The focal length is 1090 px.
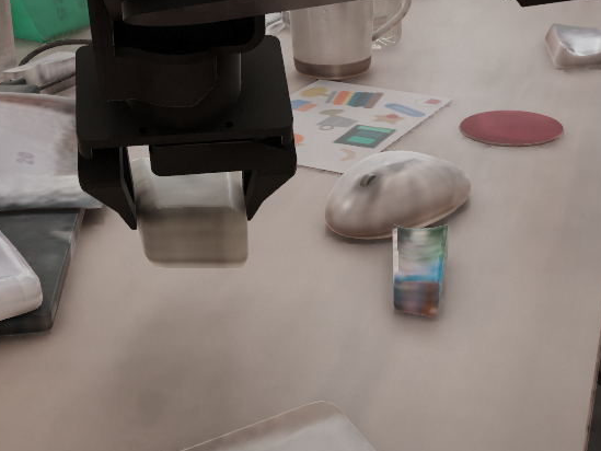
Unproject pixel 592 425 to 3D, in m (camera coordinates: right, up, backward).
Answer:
(0.490, -0.335, -1.826)

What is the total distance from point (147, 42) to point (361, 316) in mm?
254

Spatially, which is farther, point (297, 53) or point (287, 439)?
point (297, 53)

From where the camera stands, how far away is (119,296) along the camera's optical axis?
70.1 centimetres

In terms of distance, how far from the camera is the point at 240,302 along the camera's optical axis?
68.7 centimetres

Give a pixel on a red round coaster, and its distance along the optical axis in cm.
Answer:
(511, 123), 96.7 cm

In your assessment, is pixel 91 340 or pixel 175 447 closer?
pixel 175 447

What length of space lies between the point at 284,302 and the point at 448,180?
0.563ft

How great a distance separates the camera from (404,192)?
760mm

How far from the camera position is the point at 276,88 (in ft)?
1.75

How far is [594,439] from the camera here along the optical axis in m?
1.79

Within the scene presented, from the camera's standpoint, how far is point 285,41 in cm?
125.5

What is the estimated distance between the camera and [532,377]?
0.60 m

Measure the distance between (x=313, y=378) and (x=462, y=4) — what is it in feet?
2.91

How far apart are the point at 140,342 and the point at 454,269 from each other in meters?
0.21

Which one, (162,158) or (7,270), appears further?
(7,270)

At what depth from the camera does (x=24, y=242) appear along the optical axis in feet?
2.46

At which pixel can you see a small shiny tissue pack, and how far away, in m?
(569, 39), 1.158 m

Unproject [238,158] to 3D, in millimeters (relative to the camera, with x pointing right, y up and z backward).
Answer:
(-30, 33, -533)

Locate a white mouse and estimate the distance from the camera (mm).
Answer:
(431, 192), 770 mm
